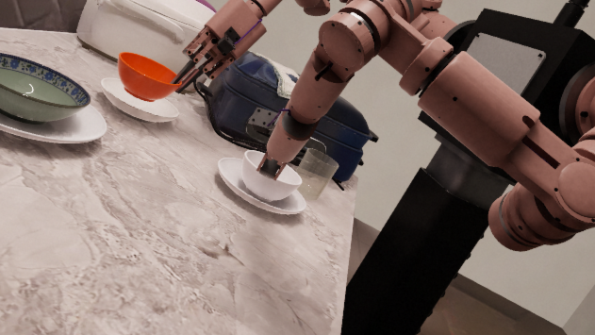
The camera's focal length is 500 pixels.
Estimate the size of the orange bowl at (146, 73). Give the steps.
Physical size ≈ 9.9 cm
Edges: (118, 65), (172, 92)
Size in pixels = √((172 − 118)² + (92 − 65)²) = 60 px
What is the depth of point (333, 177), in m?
1.19
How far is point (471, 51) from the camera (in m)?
1.07
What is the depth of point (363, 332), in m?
1.07
